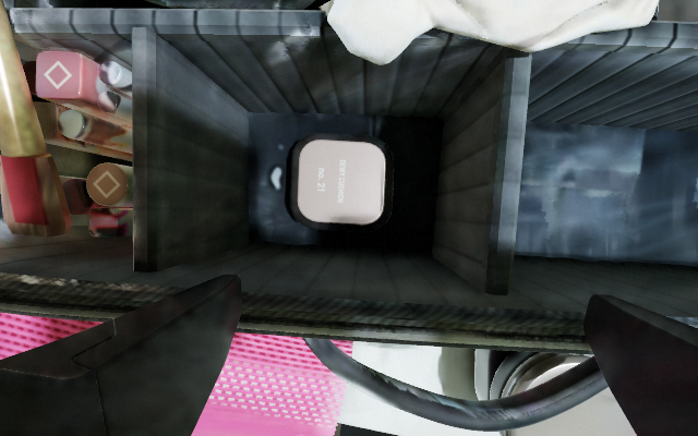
In the left-right direction, how far is the square cushion compact located at [360, 186] from the fingers?
Answer:
1.6cm to the left
Exercise: find the lateral displacement from the fingertips to the spot at [207, 134].
Answer:
9.1cm to the left
I'm trying to aim at the spot at [28, 176] — tell me the sideways and up/down shift.
Answer:
14.2cm to the left, then 1.8cm up
Forward distance along the tool axis, fingertips to the spot at [384, 351]?
Answer:
approx. 15.5cm
How far must the end effector move forward until its tips are level with the square cushion compact located at [360, 186]?
Answer:
approx. 15.7cm
What is the forward (approach-axis) distance from the jaw tips to the spot at [207, 134]?
Answer:
approx. 11.5cm
